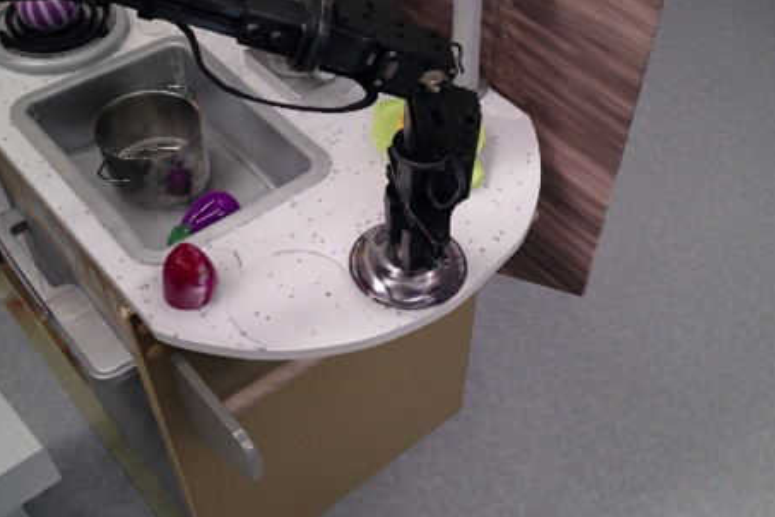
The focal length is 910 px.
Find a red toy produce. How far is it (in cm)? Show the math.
Location: (192, 285)
Opposite edges: (190, 243), (190, 309)
Size in the image = 309 - 243 = 66 px
True size ≈ 5.0 cm
Distance = focal length · true size / size in the image = 910 · 5.0 / 66 = 68.9 cm
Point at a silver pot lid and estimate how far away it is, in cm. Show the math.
Location: (382, 283)
Opposite edges: (349, 257), (465, 281)
Size in the image = √((465 - 349)² + (281 - 257)²) = 118 px
True size ≈ 9.0 cm
Distance = focal length · true size / size in the image = 910 · 9.0 / 118 = 69.4 cm
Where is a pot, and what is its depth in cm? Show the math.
Location: (166, 165)
Opposite edges: (141, 90), (159, 210)
Size in the image = √((159 - 141)² + (210 - 90)²) = 121 px
True size ≈ 11.2 cm
Distance = focal length · true size / size in the image = 910 · 11.2 / 121 = 84.2 cm
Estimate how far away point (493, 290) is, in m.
1.391
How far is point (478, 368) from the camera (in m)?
1.294
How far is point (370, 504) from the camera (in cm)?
115.2
